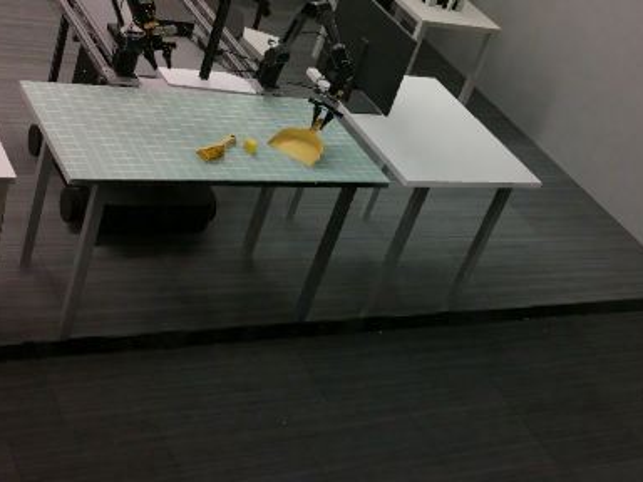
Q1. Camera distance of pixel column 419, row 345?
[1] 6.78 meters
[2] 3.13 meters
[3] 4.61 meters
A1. [3] 4.61 meters

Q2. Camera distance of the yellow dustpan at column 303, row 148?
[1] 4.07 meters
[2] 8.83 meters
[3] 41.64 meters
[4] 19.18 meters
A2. [1] 4.07 meters

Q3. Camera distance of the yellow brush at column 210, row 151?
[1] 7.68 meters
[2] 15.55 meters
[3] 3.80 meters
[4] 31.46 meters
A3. [3] 3.80 meters

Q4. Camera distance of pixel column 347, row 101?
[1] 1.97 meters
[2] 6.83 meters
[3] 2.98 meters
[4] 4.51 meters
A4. [4] 4.51 meters

